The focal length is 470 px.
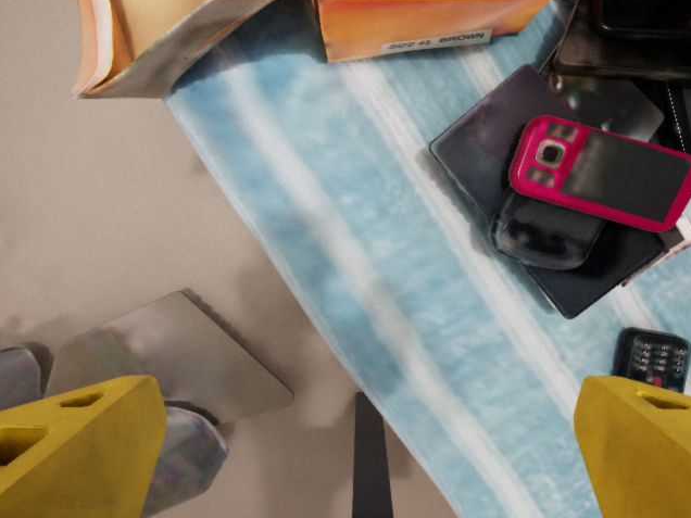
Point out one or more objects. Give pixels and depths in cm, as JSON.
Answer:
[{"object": "black slab", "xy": [673, 65], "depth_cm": 28.8}, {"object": "pink phone", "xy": [610, 176], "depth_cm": 28.4}, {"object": "white phone", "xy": [681, 228], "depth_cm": 31.9}]

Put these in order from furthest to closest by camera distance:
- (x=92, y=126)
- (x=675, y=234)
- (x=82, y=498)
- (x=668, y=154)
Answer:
(x=92, y=126), (x=675, y=234), (x=668, y=154), (x=82, y=498)

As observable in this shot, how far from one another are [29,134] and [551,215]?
34.87 inches

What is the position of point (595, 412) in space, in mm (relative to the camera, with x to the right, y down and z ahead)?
(45, 27, 85)

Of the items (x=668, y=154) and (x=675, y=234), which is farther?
(x=675, y=234)

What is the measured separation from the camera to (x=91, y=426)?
73 millimetres

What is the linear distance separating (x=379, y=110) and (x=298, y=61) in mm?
69

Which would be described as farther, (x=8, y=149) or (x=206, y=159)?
(x=8, y=149)

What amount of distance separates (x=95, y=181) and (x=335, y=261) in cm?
65.6

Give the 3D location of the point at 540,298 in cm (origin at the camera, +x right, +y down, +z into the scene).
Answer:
(14.4, 2.8, 35.0)

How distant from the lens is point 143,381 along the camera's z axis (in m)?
0.089

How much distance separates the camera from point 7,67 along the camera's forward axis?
81.7 cm

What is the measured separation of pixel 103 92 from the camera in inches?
11.99

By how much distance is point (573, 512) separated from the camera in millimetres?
364

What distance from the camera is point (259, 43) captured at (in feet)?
1.112

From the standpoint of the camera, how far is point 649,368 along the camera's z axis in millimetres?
338

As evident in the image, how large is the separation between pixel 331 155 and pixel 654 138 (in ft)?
0.723

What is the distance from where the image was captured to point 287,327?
0.831 meters
